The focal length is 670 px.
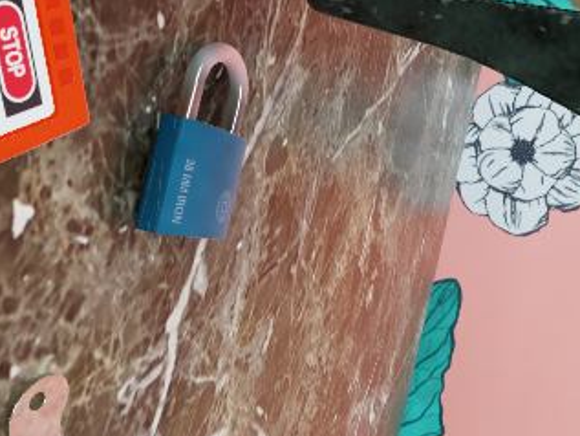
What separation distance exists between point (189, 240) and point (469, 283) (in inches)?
16.68

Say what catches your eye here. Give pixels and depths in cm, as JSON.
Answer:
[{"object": "blue padlock", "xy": [194, 191], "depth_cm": 20.2}]

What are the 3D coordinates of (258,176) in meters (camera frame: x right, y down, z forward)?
(-0.011, -0.016, 0.261)

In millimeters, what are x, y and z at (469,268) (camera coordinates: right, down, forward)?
(165, 46, 603)

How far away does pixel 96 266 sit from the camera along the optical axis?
0.634 ft

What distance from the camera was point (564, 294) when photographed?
567 mm

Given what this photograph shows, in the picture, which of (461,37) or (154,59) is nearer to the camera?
(461,37)

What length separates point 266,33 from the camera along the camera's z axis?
0.799 feet

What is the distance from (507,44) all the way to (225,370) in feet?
0.665

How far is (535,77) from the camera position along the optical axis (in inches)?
3.75

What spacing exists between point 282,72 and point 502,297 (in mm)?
402

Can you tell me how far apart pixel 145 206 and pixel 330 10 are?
9.8 centimetres

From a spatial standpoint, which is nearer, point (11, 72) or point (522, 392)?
point (11, 72)

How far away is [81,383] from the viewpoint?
199 mm

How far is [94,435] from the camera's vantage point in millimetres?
209

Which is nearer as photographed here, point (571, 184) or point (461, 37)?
point (461, 37)

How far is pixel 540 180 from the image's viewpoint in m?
0.585

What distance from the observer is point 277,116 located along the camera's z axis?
0.865 feet
